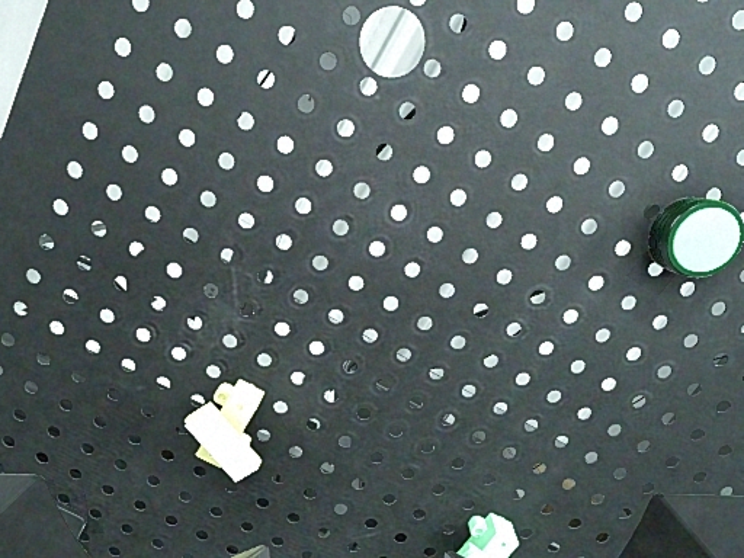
Tool tip moves 110 millimeters along its heading. Still short of the green push button @ (x=689, y=233) afterwards? Format: JSON
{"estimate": false}

Which one, up or down in the camera frame, makes the tool point straight at the green push button @ (x=689, y=233)? Format: JSON
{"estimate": "up"}

I need to point straight at the yellow white block @ (x=237, y=467). How much left/right, how much up/down (mm)? Format: JSON Count left and down as positive.
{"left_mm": 49, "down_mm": -3}

Tell me which way, left or right, the TCP should go for the green push button @ (x=689, y=233). Format: JSON
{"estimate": "right"}

Identify whether the point at (x=225, y=314) is left or right of the gripper in the image. Format: JSON
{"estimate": "left"}

how far to strafe and how far to raise or lower to aim at the point at (x=150, y=162)
Use mm. Format: JSON Count left and down as positive.
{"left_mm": 77, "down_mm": -118}

I need to point straight at the point at (x=548, y=182). How much left/right, how much up/down (mm)? Format: JSON Positive means left and down.
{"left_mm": -69, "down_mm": -111}

